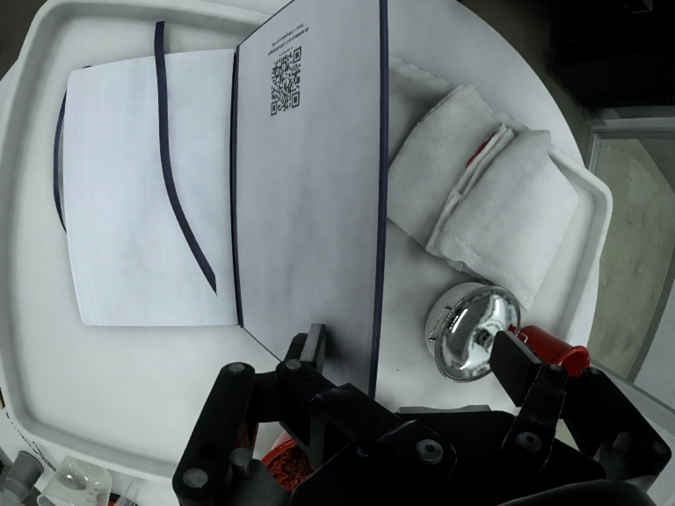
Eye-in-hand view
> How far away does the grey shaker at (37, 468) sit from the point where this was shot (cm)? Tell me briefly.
Its depth is about 23.0cm.
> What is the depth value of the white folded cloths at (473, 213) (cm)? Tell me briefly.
I'd estimate 25.9cm.
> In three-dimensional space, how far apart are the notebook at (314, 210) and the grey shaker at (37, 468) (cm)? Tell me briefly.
Best guess: 50.0cm.
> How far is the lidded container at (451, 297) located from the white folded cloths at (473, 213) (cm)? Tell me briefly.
My estimate is 7.8cm.
